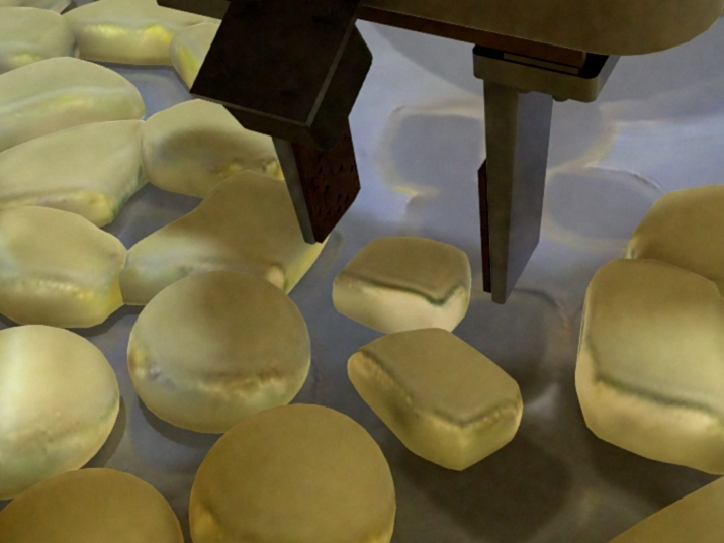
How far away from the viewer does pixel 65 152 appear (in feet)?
1.098

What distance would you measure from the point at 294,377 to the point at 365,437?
3.6 centimetres

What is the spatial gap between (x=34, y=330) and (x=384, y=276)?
0.097 metres

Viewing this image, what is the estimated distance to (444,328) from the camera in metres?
0.278

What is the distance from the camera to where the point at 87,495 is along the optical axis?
0.218 metres

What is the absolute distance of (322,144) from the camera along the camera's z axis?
19.6 cm

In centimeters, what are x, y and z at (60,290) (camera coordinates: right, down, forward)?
(-9.0, 0.6, 28.8)

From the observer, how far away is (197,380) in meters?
0.251

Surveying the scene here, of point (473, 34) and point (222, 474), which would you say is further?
point (222, 474)

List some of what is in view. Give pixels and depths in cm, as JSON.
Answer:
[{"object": "small dough ball", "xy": [15, 420], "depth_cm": 24.1}, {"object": "small dough chunk", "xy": [431, 280], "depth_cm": 27.6}]

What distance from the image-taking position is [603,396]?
24.3 cm

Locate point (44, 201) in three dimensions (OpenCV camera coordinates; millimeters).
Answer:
(-105, -23, 324)

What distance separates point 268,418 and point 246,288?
0.156 feet

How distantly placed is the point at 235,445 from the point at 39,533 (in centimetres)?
4.7

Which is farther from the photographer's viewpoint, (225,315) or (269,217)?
(269,217)

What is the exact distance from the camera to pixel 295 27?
0.619 feet

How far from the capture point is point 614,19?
175 millimetres

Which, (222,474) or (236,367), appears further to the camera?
(236,367)
